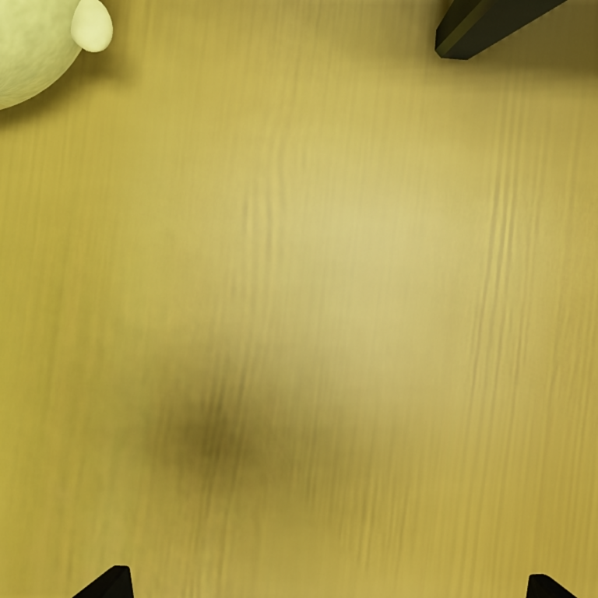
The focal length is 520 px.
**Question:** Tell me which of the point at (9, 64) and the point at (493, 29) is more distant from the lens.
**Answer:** The point at (493, 29).

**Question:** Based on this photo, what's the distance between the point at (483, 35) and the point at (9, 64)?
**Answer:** 23.5 cm.

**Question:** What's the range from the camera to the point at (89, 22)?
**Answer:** 23.9 cm.

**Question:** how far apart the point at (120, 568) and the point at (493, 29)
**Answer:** 29.3 cm.

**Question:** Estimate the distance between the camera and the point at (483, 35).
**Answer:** 28.0 cm.

